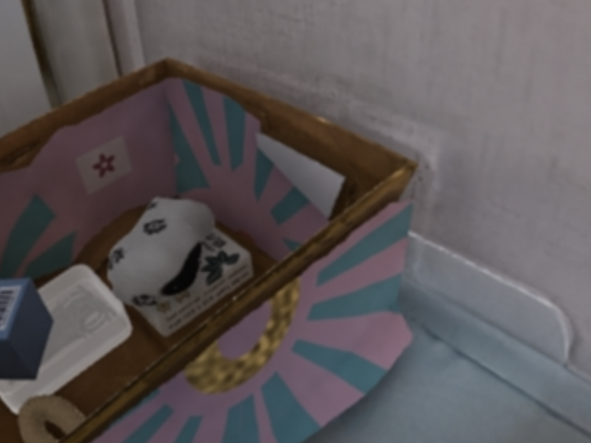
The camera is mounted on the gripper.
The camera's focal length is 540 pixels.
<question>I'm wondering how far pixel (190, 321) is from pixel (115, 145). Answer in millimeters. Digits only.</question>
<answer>107</answer>
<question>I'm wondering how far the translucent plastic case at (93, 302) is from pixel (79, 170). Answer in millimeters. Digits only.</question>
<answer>73</answer>
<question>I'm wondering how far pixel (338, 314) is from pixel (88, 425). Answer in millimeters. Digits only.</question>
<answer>105</answer>
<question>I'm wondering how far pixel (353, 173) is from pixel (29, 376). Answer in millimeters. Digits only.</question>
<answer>176</answer>
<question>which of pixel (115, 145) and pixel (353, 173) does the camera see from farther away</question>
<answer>pixel (115, 145)</answer>
